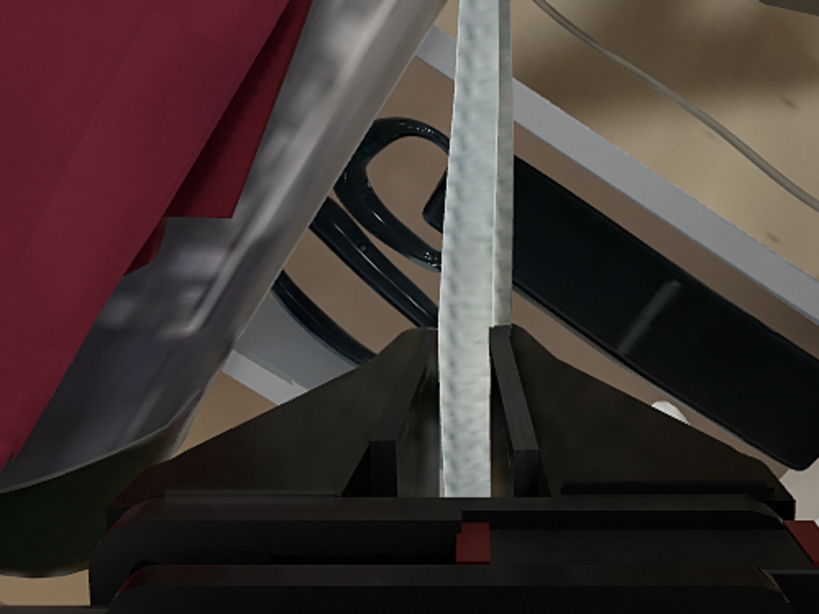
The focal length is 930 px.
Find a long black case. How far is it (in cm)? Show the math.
Location: (680, 314)
Endpoints: (629, 372), (693, 275)
Apparent size = sqrt((693 - 629)^2 + (372 - 275)^2) = 116 px
True size: about 3.8 cm
Depth = focal length * true size / apparent size = 930 * 3.8 / 116 = 30.5 cm
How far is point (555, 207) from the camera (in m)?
0.286
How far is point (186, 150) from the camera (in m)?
0.207
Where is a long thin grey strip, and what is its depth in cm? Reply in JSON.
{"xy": [465, 407], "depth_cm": 16.2}
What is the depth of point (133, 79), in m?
0.202
